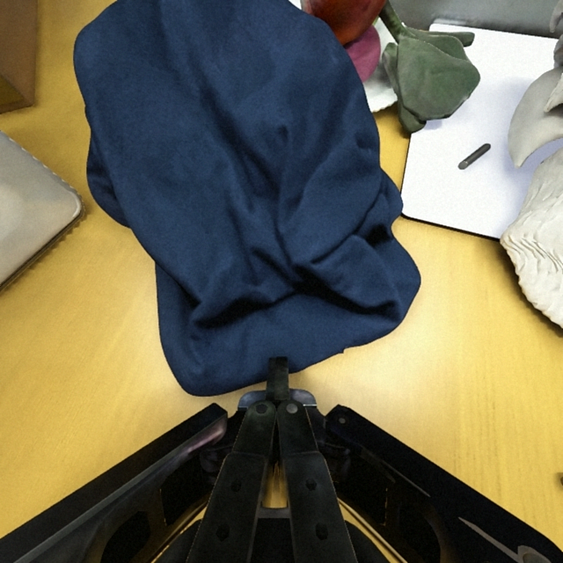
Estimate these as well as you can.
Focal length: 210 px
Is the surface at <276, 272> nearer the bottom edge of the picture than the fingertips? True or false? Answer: false
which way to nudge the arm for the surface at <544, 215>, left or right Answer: right
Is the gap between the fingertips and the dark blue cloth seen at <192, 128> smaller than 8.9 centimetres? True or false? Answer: false
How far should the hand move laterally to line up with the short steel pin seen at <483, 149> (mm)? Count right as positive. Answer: +173
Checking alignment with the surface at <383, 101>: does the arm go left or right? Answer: right
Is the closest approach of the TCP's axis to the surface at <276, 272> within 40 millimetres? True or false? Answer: false
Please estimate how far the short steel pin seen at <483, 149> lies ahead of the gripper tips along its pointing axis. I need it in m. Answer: 0.078
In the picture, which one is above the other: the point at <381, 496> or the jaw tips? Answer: the jaw tips
